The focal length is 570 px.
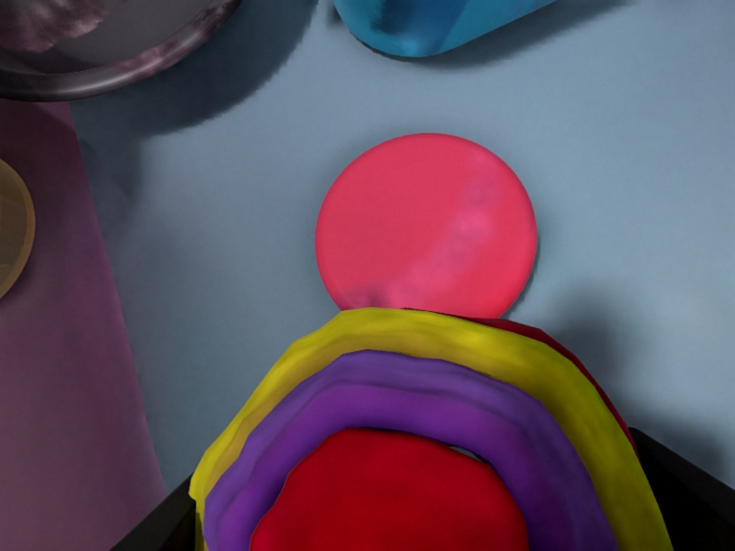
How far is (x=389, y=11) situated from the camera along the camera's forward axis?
0.19 m

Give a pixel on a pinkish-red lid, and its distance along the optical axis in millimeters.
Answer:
(446, 228), 180 millimeters

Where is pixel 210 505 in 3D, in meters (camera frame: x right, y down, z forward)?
(-0.021, 0.030, 0.075)

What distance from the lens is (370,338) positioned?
0.08 metres

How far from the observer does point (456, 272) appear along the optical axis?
0.18 m

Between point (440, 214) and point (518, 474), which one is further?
point (440, 214)

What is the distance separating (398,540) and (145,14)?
0.771ft

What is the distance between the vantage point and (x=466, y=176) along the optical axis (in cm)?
18.4

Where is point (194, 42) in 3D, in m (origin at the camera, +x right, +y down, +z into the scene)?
(-0.056, -0.075, 0.184)

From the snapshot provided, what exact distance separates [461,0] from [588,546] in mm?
173

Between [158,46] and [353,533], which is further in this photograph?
[158,46]

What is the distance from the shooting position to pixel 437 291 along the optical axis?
176mm

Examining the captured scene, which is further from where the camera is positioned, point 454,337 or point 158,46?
point 158,46

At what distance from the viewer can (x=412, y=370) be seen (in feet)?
0.24

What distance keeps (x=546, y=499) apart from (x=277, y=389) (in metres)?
0.04

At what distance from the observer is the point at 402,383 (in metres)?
0.07

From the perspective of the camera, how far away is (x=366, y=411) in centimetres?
6.9

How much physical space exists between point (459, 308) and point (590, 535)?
0.11 metres
